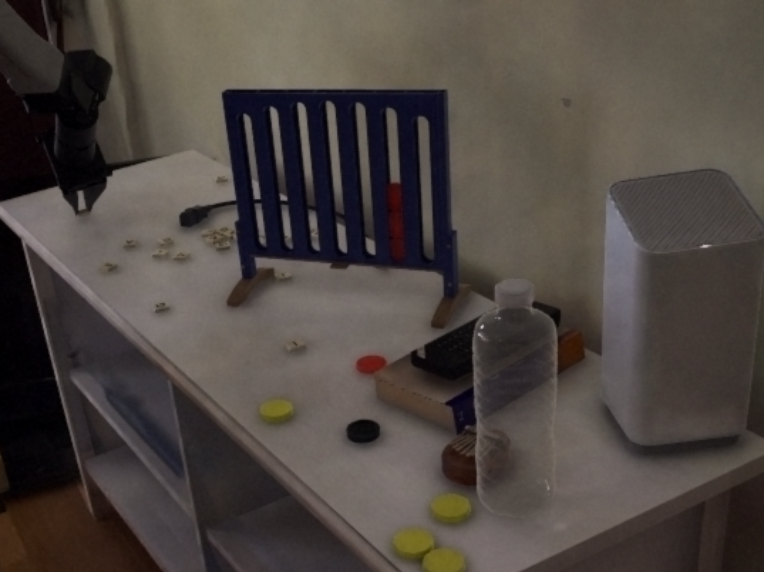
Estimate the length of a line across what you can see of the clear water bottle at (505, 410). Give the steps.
True size ≈ 6.0 cm
Endpoints: (475, 410), (554, 410)
Size in the image = 554 − 475 = 79 px
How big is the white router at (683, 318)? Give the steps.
True size ≈ 23.6 cm
Endpoints: (679, 450), (688, 171)
Size in the image = √((688 − 679)² + (450 − 171)²) = 279 px
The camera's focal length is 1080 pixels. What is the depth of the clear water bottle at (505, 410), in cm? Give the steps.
Depth = focal length × true size ÷ size in the image = 1080 × 6.0 ÷ 79 = 82.0 cm
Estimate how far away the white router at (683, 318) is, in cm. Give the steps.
Depth = focal length × true size ÷ size in the image = 1080 × 23.6 ÷ 279 = 91.4 cm
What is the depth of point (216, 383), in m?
1.152
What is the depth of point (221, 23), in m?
1.862
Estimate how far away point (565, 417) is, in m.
1.010
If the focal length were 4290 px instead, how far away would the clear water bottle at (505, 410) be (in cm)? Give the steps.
Depth = focal length × true size ÷ size in the image = 4290 × 6.0 ÷ 79 = 325.8 cm
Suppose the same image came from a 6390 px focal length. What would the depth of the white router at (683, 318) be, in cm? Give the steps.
Depth = focal length × true size ÷ size in the image = 6390 × 23.6 ÷ 279 = 540.5 cm
